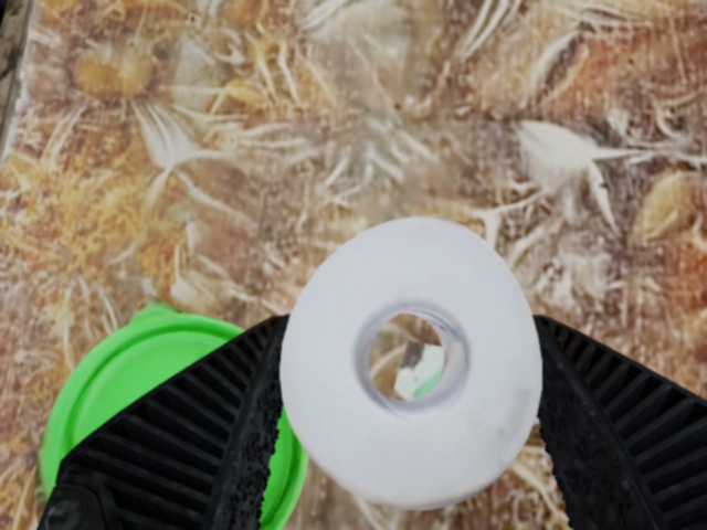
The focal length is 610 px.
* **estimated depth of the white spool at (330, 337):** 11.3 centimetres.
* **camera depth of the surface at (363, 300):** 11.3 centimetres.
* **the surface at (83, 523) distance from viewpoint:** 8.4 centimetres.
* **camera proximity the surface at (158, 528) vs the surface at (445, 379):** The surface at (158, 528).
